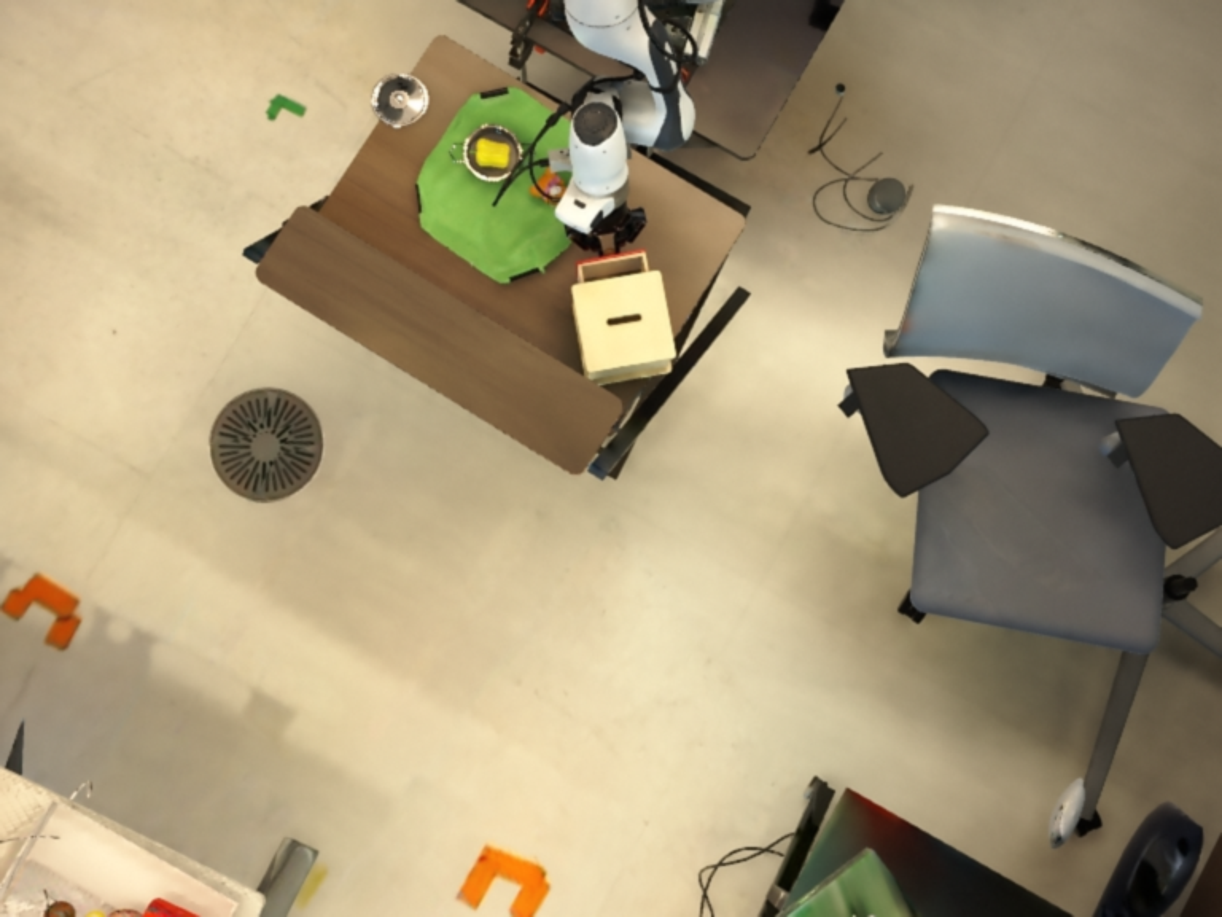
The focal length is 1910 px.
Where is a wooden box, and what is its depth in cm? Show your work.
Location: (608, 293)
Endpoints: (609, 248), (632, 378)
Apparent span = √((632 − 609)² + (378 − 248)²) = 132 px
Real span ≈ 22.1 cm
Depth = focal length × real span ÷ apparent span = 1910 × 22.1 ÷ 132 = 319.8 cm
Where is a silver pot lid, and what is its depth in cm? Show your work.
Location: (401, 109)
Endpoints: (371, 100), (428, 100)
Apparent span = 428 − 371 = 57 px
Real span ≈ 9.8 cm
Depth = focal length × real span ÷ apparent span = 1910 × 9.8 ÷ 57 = 328.4 cm
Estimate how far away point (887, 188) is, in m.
3.94
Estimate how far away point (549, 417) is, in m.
3.07
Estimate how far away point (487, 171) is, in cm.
325.6
